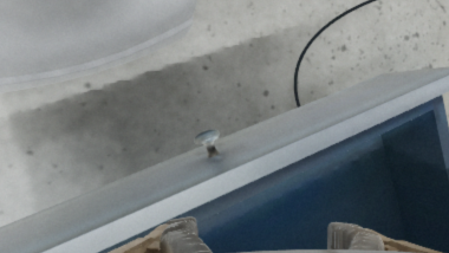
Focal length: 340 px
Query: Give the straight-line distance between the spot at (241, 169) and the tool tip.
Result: Estimated at 142mm.
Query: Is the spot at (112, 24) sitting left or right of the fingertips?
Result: Pretty sure it's left.
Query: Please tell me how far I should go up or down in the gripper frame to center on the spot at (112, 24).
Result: Approximately 194mm up.
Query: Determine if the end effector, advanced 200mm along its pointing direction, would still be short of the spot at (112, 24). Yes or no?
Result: Yes.
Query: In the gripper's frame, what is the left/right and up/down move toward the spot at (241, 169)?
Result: Go 13mm left and 21mm up.
